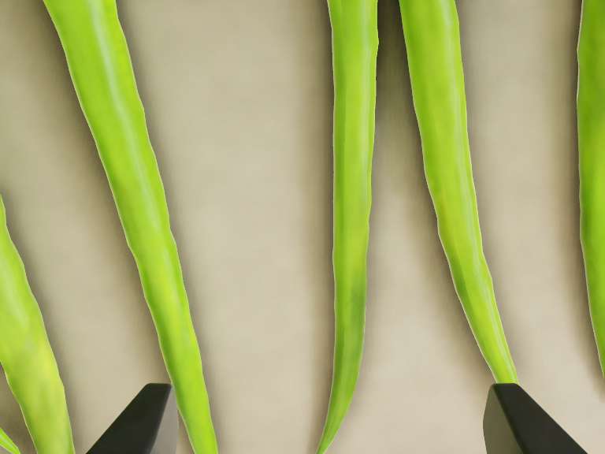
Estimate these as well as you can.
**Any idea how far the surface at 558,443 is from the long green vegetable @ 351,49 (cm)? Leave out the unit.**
13.9

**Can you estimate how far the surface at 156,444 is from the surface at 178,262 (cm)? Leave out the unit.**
14.9

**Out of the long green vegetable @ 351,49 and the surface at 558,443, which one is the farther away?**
long green vegetable @ 351,49

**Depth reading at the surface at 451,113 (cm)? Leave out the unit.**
21.2

